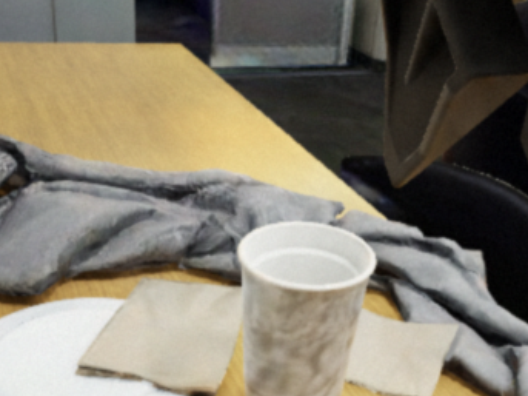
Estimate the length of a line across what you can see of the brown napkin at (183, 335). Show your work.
True span ~ 10.6 cm
Opposite edges: (107, 321), (235, 346)
Span in the image = sqrt((235 - 107)**2 + (346 - 321)**2) = 130 px
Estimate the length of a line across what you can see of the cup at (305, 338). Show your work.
True span ~ 7.3 cm
Opposite edges: (243, 338), (353, 338)
Span in the image = 353 - 243 = 110 px
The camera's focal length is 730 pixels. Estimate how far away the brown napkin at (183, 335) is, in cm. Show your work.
Depth = focal length * true span / span in the image = 730 * 10.6 / 130 = 59.5 cm
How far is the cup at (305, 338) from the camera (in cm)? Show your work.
Depth = focal length * true span / span in the image = 730 * 7.3 / 110 = 48.4 cm
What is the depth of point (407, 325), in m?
0.662
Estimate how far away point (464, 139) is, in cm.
161.9
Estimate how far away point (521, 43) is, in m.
0.169
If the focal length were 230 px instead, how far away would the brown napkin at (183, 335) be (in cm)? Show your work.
Depth = focal length * true span / span in the image = 230 * 10.6 / 130 = 18.8 cm
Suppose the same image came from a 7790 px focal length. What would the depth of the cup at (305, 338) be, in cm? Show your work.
Depth = focal length * true span / span in the image = 7790 * 7.3 / 110 = 517.0 cm
